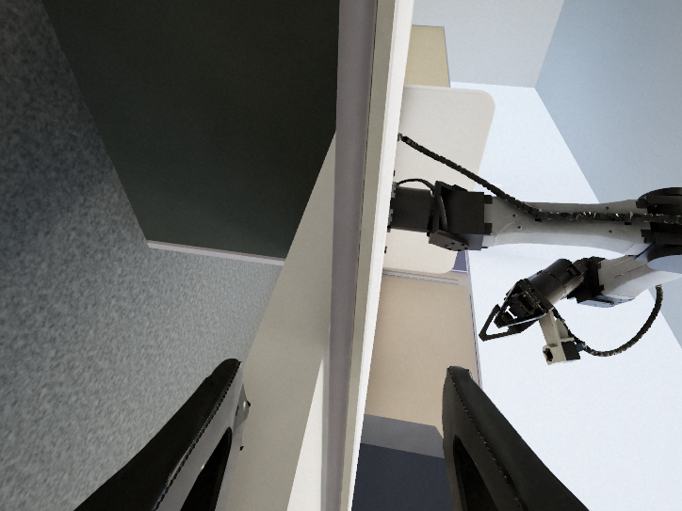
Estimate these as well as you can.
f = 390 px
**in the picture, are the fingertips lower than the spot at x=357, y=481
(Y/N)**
N.

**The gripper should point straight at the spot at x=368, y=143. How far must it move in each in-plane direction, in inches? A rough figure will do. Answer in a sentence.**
Shift 0 in right and 2 in up.

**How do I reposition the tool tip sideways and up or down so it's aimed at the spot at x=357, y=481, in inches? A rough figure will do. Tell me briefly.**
About 0 in right and 12 in down.

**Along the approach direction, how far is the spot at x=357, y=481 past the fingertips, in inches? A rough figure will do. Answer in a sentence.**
It's 5 in.

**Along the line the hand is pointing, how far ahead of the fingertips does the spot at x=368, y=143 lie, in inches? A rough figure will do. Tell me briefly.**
Around 1 in to go.

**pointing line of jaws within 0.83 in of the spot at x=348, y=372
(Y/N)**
N

